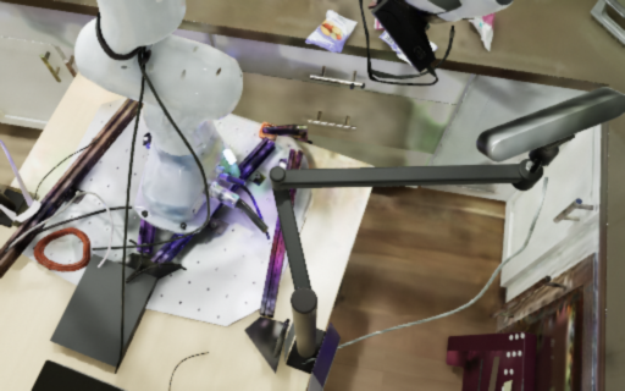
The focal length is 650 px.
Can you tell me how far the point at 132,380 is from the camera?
3.878 ft

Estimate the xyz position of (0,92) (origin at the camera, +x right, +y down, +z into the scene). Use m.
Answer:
(-0.962, -0.318, 2.007)

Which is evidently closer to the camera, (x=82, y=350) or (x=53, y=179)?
(x=82, y=350)

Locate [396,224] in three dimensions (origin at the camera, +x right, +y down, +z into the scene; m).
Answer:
(0.288, 0.099, 2.241)

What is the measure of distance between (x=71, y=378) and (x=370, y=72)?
2.422 ft

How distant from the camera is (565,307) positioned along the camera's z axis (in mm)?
1502

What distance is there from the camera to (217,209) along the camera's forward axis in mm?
1283

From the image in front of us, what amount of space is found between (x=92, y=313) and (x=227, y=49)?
690 mm

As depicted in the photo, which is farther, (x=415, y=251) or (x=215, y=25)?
(x=415, y=251)

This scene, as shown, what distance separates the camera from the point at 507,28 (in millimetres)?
1441

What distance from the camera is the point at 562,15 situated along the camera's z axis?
4.772ft

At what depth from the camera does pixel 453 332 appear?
83.29 inches

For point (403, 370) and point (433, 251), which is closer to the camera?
point (403, 370)

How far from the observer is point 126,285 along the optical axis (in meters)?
1.215

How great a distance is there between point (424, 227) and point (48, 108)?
1.293m

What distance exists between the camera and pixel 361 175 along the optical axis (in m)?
0.838

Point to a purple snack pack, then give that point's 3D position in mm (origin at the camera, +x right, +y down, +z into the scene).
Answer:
[330, 29], at (38, -357, 1403)

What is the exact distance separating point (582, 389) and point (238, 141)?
0.867 meters
